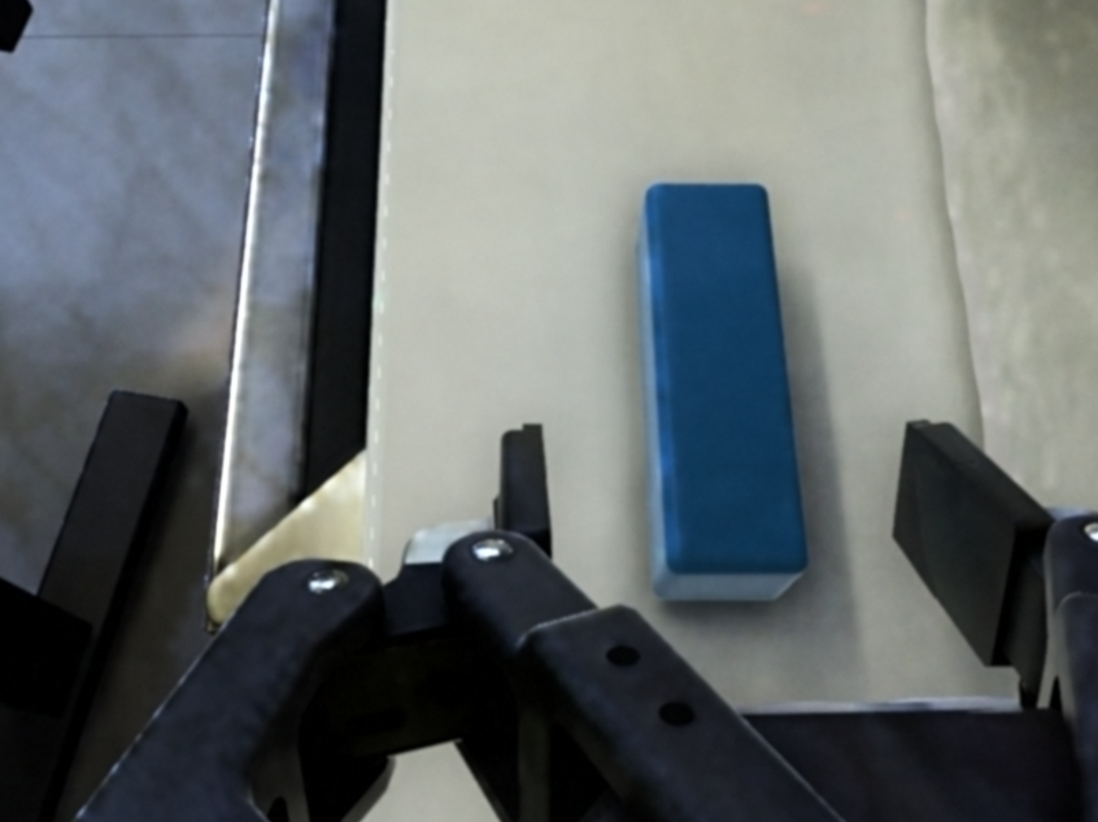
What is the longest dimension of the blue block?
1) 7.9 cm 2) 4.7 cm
1
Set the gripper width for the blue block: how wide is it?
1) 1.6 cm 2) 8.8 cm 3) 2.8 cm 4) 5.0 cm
3
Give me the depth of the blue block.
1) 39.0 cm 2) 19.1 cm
2
